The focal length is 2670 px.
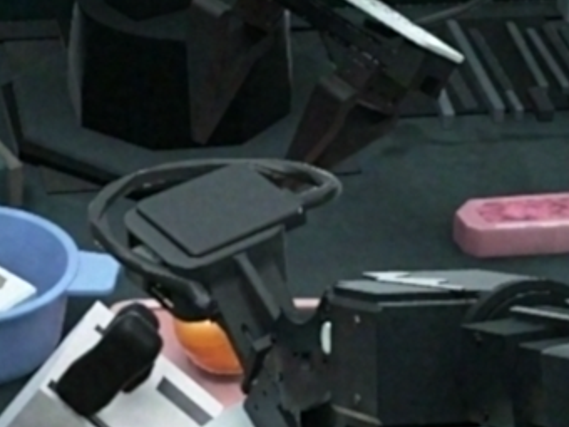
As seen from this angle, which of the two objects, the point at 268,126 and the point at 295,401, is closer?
the point at 295,401

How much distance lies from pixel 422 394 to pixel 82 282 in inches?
23.94

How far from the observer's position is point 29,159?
1.540 m

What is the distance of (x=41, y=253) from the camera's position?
1.382 m

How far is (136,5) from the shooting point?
1524 millimetres

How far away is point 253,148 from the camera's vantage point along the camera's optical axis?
154.6 centimetres

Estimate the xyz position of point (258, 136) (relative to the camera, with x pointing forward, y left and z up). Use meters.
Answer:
(1.560, 0.015, 0.045)

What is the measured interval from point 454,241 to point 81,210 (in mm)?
210

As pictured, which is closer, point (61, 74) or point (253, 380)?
point (253, 380)

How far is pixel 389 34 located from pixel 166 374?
0.774ft

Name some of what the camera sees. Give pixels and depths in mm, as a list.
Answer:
- knife (99, 365): 1114 mm

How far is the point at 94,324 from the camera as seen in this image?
46.43 inches

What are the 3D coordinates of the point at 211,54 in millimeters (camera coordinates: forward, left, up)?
(1343, 37, 80)

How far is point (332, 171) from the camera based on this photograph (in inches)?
60.77

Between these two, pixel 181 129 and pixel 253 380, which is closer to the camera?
pixel 253 380

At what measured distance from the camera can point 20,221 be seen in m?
1.386

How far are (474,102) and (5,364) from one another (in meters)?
0.417

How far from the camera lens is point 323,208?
1.508 m
